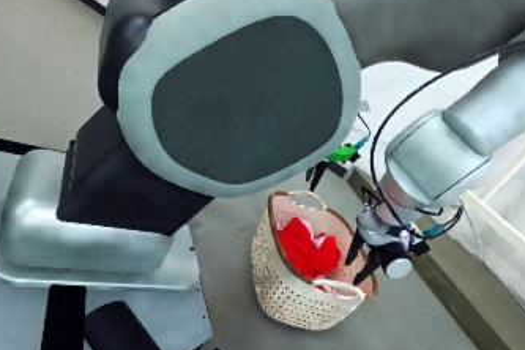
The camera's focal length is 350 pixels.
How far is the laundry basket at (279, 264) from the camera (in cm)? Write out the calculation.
True span ≈ 29.0 cm
Opposite edges: (268, 199), (337, 322)
Span in the image = sqrt((337 - 268)^2 + (322 - 199)^2) = 141 px
Distance = focal length * true span / span in the image = 350 * 29.0 / 141 = 72.0 cm
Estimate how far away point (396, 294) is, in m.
1.01
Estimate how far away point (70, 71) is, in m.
1.20
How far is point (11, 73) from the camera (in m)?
1.03
